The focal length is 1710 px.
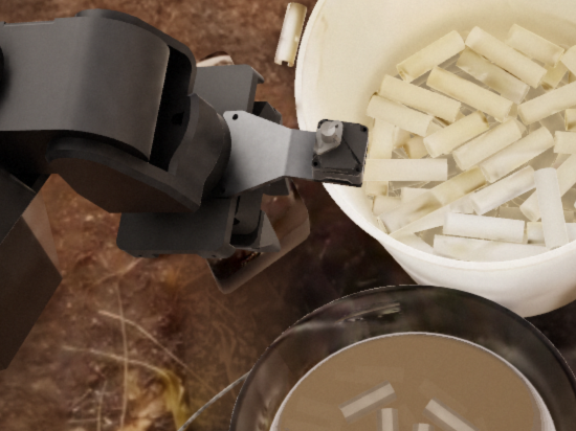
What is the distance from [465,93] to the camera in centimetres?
134.3

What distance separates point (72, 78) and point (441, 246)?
56.2cm

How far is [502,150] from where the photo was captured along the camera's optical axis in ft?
4.410

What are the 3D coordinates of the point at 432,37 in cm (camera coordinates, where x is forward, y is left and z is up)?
(137.5, -11.6, 14.3)

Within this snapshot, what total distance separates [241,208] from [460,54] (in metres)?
0.549

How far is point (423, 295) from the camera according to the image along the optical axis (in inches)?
49.98

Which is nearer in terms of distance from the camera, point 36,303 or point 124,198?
point 124,198

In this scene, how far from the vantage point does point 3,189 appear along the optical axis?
83.6 cm

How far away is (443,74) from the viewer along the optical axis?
53.05 inches

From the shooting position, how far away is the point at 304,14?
1499 mm

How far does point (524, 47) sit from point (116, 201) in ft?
1.928

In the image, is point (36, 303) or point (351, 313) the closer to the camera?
point (351, 313)

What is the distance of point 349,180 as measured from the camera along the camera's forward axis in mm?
842

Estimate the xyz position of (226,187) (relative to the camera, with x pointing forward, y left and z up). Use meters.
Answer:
(0.864, 0.031, 0.014)

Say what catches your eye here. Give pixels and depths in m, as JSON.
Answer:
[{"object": "dark round container", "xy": [484, 368], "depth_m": 1.316}, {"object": "cream white tube", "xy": [513, 64], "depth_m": 1.348}]

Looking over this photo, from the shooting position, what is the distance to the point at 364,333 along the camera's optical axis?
1.319m

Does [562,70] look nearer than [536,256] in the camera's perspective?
No

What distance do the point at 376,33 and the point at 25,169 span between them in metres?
0.498
